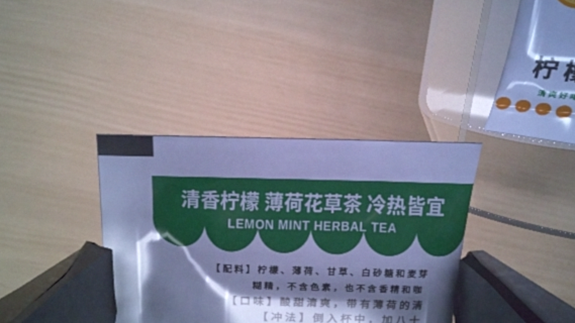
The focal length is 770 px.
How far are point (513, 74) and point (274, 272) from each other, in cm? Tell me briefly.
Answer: Around 11.4cm.
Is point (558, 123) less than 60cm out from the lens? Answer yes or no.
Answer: yes
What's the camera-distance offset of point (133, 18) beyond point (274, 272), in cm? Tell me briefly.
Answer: Estimated 17.2cm.
